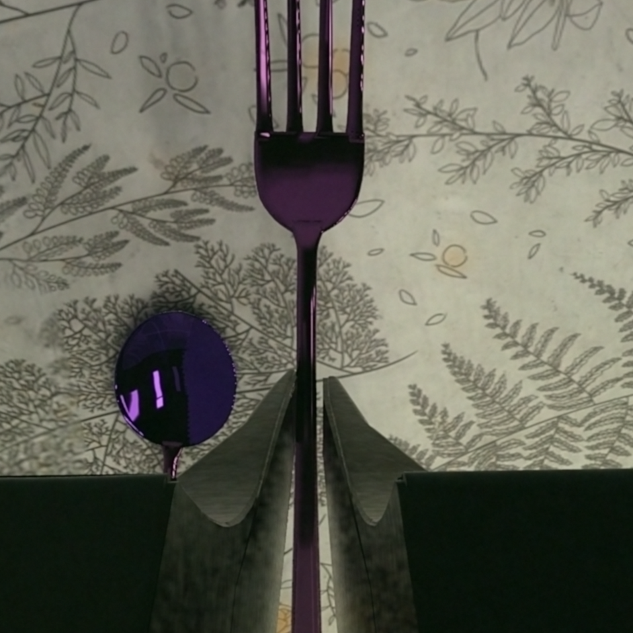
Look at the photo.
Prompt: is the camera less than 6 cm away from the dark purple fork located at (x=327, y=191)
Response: no

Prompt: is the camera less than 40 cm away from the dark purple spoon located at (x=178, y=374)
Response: yes

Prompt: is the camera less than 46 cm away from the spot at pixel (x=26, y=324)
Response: yes

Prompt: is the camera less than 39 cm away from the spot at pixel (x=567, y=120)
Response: yes

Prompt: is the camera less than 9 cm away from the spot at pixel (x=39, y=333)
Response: no

